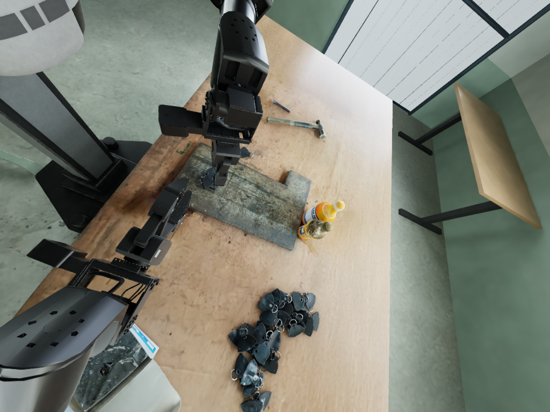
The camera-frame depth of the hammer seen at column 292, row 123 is 0.79 m.
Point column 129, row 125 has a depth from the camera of 1.35 m.
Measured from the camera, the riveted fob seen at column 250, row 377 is 0.45 m away.
